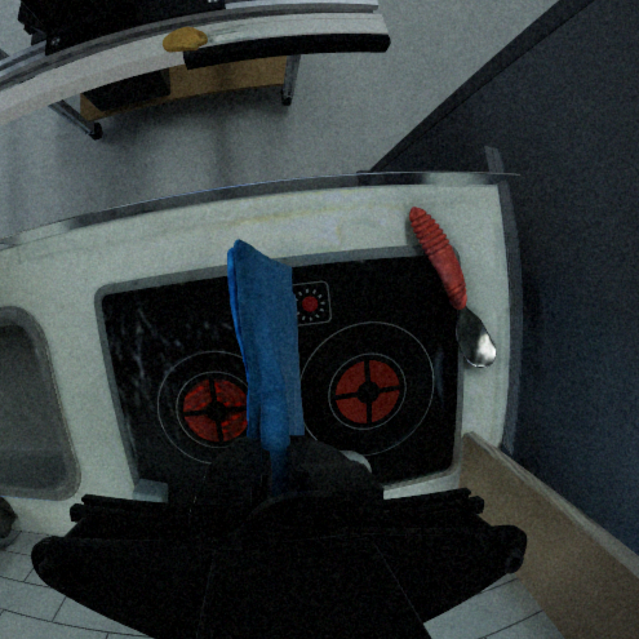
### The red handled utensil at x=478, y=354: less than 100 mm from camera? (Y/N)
N

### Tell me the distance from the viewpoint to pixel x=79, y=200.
The camera sees pixel x=79, y=200 at a depth of 685 mm.

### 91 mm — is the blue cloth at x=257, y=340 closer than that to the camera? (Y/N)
N

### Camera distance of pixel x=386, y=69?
Pixel x=386, y=69 appears at a camera distance of 761 mm.

